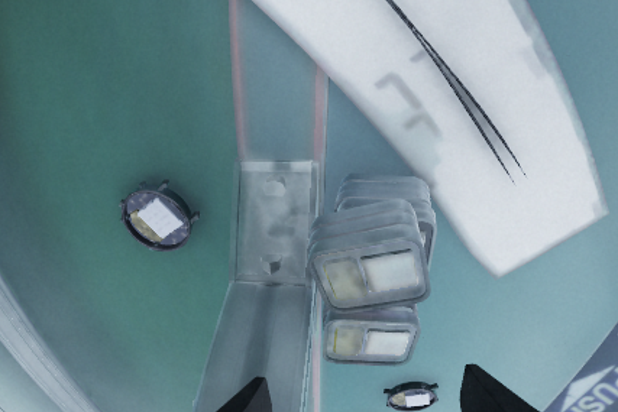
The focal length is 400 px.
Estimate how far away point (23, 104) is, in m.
0.164
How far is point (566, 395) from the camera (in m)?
0.454
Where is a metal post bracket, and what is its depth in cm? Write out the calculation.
Location: (272, 236)
Endpoints: (271, 287), (276, 159)
Size in the image = sqrt((276 - 271)**2 + (287 - 159)**2) = 128 px
Physical size ~ 6.1 cm
Distance = focal length * physical size / size in the image = 400 * 6.1 / 128 = 19.1 cm
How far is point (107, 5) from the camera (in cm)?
13.7
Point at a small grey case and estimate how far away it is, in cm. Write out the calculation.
Location: (392, 268)
Endpoints: (314, 280), (426, 261)
Size in the image = sqrt((426 - 314)**2 + (280 - 261)**2) = 114 px
Physical size ~ 4.4 cm
Distance = focal length * physical size / size in the image = 400 * 4.4 / 114 = 15.4 cm
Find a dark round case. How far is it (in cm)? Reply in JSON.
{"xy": [161, 213], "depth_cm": 19.9}
